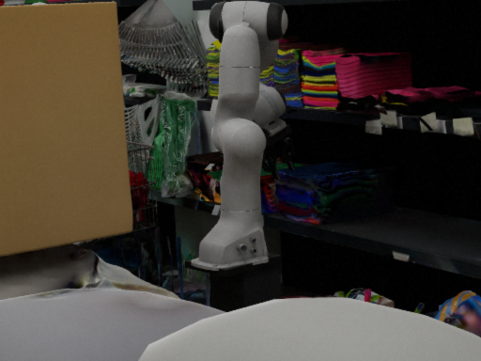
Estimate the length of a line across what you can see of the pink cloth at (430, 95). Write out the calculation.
Actual span: about 26.0 cm
Endpoints: (385, 95), (474, 95)
Span in pixels = 474 - 385 = 89 px
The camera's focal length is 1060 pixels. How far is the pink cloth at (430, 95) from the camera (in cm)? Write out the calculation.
Distance from the camera = focal length * actual span / span in pixels = 1060 * 26.0 / 89 = 309.7 cm
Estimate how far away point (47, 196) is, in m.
2.470
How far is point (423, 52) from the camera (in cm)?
341.3
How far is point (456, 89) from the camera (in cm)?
311.2
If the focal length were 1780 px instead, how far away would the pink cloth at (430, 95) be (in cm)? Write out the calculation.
Distance from the camera = focal length * actual span / span in pixels = 1780 * 26.0 / 89 = 520.0 cm
